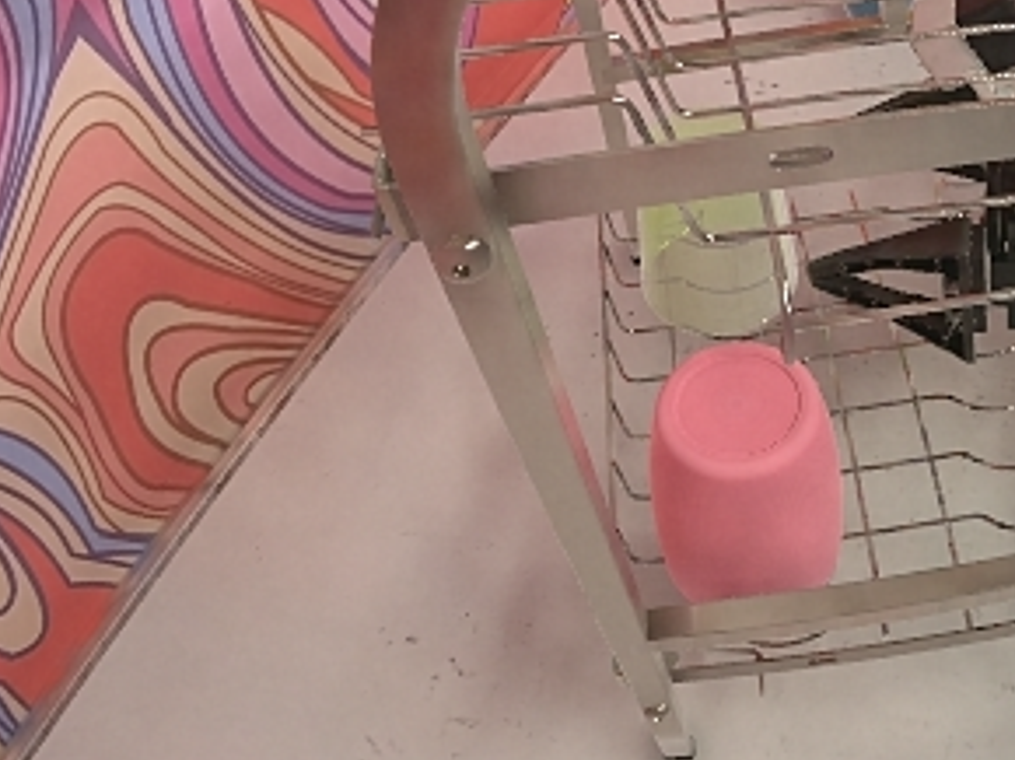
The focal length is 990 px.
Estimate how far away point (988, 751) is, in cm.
37.2
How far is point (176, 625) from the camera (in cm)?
48.8
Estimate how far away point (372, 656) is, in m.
0.460
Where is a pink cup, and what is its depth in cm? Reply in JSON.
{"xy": [771, 474], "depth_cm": 31.9}
